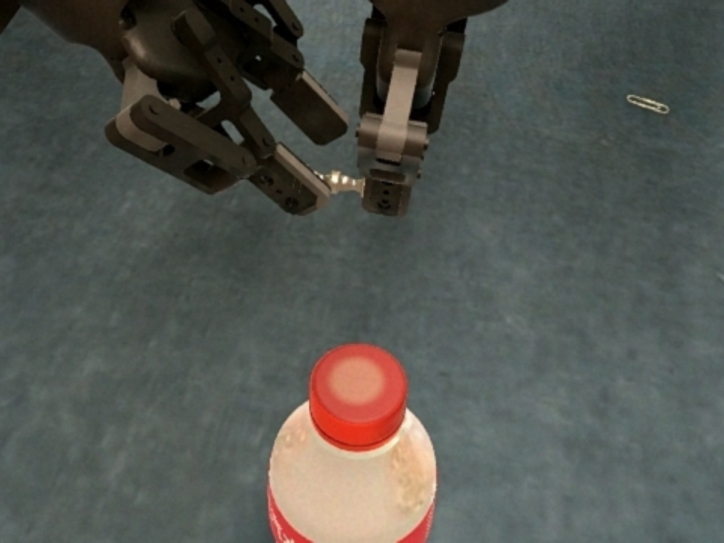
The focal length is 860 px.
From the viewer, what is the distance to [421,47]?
31.2cm

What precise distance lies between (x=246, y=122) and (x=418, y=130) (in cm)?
8.8

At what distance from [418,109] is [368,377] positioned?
14.2 centimetres

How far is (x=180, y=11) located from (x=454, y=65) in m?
0.118

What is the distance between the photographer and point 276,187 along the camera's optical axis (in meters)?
0.386

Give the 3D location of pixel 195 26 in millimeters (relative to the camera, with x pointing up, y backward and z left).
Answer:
(100, -349, 68)

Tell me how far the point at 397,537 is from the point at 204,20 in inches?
8.58

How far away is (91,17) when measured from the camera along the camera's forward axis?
12.90 inches

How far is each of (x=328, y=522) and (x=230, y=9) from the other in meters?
0.220

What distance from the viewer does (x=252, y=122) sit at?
370 mm

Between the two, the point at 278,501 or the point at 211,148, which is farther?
the point at 211,148

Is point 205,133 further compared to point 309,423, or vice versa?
point 205,133

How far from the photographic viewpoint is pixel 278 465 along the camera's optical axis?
29.8 centimetres

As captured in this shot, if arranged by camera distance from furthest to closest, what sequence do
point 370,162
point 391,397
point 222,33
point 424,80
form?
point 222,33 > point 370,162 > point 424,80 > point 391,397

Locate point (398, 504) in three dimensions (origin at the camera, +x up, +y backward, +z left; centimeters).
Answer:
(-7.8, -28.8, -1.2)

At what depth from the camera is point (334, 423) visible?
0.258 m

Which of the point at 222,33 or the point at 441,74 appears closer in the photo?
the point at 441,74

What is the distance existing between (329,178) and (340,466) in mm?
178

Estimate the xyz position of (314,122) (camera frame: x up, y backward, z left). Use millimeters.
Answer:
(74, -430, 24)

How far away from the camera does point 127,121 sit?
32.7 cm

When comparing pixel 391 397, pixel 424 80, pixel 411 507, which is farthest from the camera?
pixel 424 80

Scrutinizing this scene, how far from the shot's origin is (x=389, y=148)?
31.6 cm

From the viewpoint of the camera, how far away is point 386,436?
26.7 centimetres
